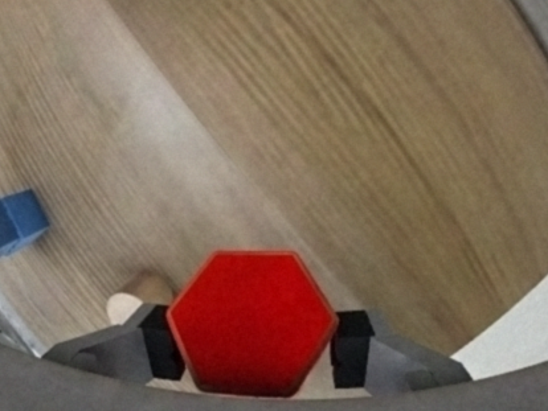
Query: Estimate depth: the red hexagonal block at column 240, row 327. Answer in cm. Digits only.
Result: 7.5
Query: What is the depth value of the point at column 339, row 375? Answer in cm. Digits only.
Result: 7.9
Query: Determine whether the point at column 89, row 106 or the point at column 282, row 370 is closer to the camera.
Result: point at column 282, row 370
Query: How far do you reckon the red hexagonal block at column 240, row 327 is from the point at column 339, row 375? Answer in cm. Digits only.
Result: 3.0
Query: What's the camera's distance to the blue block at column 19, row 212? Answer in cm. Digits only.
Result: 16.0
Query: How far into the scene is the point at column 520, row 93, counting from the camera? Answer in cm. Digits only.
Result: 13.7
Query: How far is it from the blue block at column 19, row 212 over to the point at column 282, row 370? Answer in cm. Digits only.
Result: 18.4
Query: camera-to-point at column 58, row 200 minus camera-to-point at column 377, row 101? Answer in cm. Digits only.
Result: 3.0
